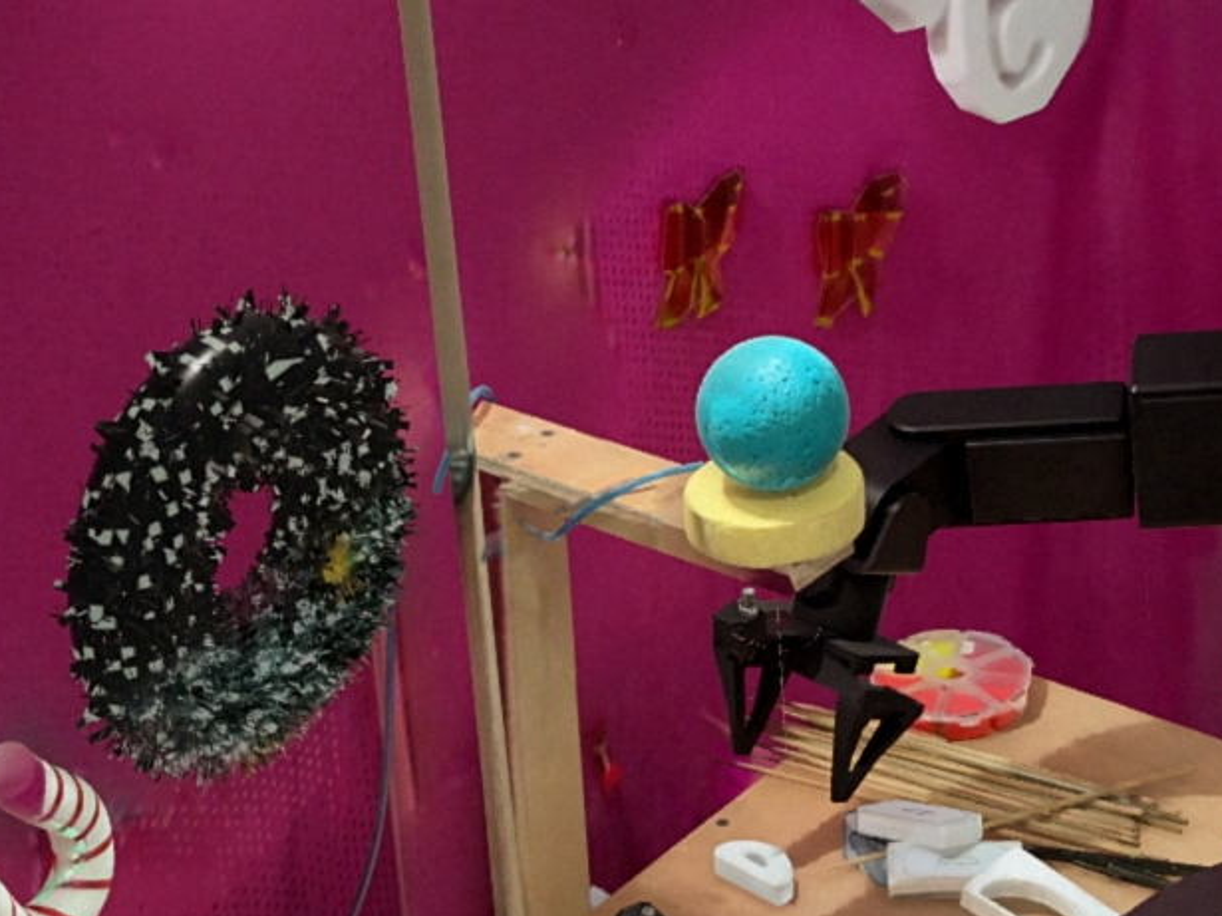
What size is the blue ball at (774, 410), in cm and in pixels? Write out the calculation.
Actual size ≈ 8.8 cm
Edges: (719, 466), (826, 359)
Size in the image = √((826 - 719)² + (466 - 359)²) = 151 px
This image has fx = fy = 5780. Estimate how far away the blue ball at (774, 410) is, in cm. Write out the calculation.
Depth = focal length · actual size / size in the image = 5780 · 8.8 / 151 = 336.8 cm
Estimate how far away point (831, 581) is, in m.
3.589
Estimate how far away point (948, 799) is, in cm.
378.1
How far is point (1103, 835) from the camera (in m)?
3.742
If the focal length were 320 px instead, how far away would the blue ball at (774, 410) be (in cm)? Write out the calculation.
Depth = focal length · actual size / size in the image = 320 · 8.8 / 151 = 18.6 cm
